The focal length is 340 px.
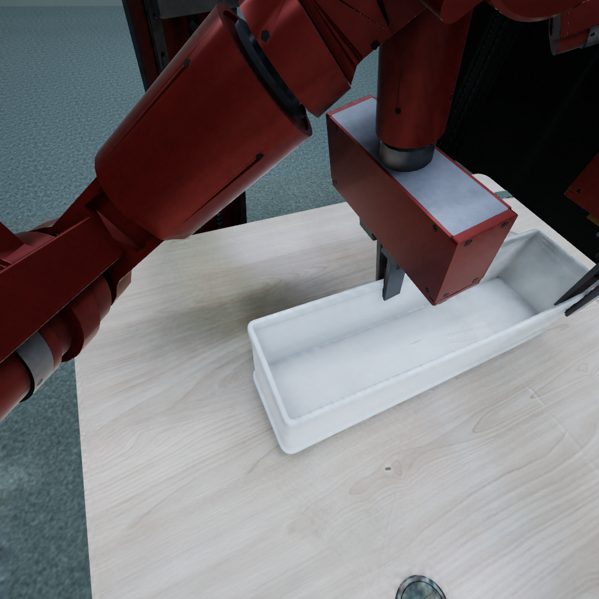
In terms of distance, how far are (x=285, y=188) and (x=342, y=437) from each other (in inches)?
59.20

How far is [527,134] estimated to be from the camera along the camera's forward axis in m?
1.59

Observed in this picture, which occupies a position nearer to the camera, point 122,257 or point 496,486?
point 122,257

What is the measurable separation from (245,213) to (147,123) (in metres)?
0.64

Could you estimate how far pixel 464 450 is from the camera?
0.37m

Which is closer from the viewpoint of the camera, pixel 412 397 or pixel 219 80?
pixel 219 80

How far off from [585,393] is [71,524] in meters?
1.09

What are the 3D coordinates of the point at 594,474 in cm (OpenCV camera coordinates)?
(32.4, 19.2, 37.0)

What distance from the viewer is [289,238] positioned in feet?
1.80

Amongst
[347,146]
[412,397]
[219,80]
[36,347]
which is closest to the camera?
[219,80]

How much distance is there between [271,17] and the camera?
11.6 centimetres

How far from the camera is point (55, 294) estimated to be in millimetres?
152

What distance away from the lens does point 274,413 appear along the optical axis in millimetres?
327

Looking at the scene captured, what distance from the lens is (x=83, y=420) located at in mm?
355

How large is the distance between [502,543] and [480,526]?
0.02m

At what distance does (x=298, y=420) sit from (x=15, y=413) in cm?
108.8

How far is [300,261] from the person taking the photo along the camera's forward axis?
0.52 m

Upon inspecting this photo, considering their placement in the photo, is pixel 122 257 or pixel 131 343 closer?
pixel 122 257

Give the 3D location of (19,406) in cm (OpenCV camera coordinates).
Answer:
(-80.7, 30.8, 96.8)

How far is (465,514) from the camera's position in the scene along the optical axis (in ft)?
1.10

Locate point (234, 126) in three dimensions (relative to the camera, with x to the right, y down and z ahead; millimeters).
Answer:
(-25, -68, 132)

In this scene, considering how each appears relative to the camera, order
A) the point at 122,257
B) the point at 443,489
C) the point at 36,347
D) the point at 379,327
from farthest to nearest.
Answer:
1. the point at 379,327
2. the point at 443,489
3. the point at 122,257
4. the point at 36,347

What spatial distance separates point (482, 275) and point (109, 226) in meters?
0.25
